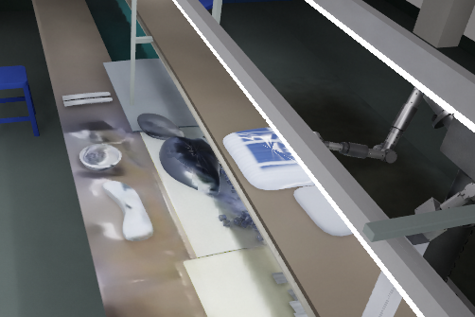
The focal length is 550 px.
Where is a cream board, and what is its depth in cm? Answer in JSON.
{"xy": [199, 206], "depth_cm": 243.4}
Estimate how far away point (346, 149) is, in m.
2.379
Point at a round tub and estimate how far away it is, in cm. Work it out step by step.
Pixel: (99, 156)
Opposite edges: (79, 157), (121, 157)
Size in pixels = 121 − 79 = 42 px
Real size ≈ 19.8 cm
Distance = focal length × real size ÷ size in pixels = 550 × 19.8 ÷ 42 = 259.3 cm
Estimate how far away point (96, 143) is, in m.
2.796
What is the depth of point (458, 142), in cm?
220.8
